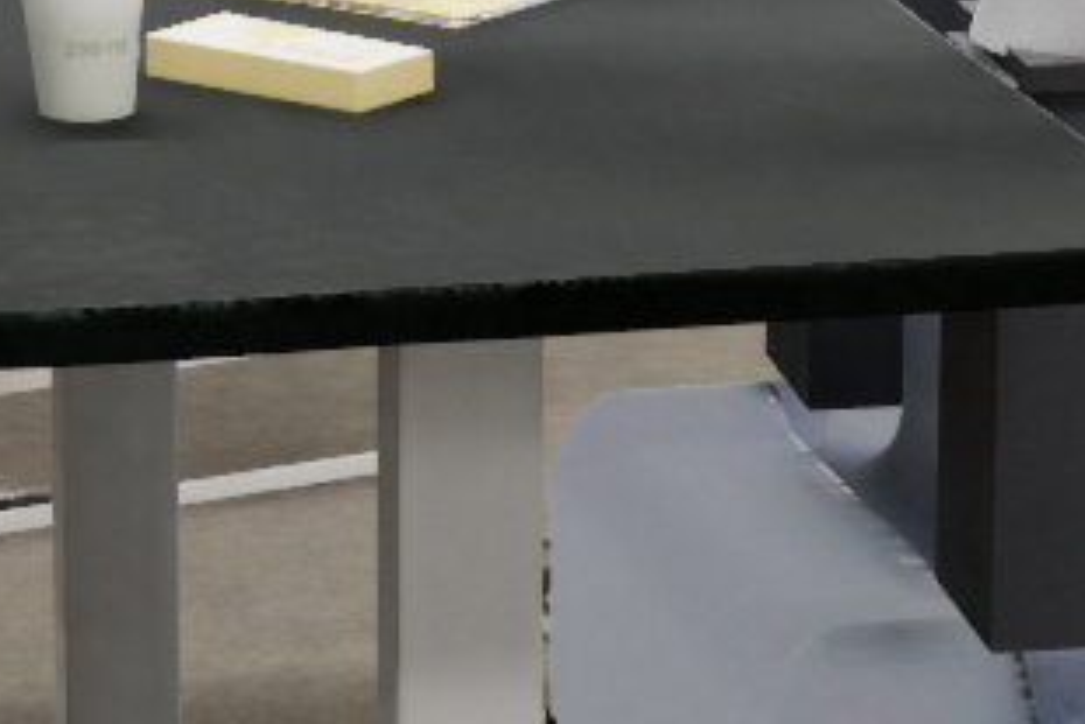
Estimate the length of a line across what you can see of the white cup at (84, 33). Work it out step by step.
Real span ≈ 6.0 cm
Edge pixels: (28, 33), (139, 33)
Span in pixels = 139 − 28 = 111 px
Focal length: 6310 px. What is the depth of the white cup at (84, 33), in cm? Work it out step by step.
Depth = focal length × real span / span in pixels = 6310 × 6.0 / 111 = 341.1 cm
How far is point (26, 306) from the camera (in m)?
3.043
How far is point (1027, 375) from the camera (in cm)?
356.0
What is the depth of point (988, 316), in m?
3.572
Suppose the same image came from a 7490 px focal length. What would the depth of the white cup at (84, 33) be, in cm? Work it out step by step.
Depth = focal length × real span / span in pixels = 7490 × 6.0 / 111 = 404.9 cm
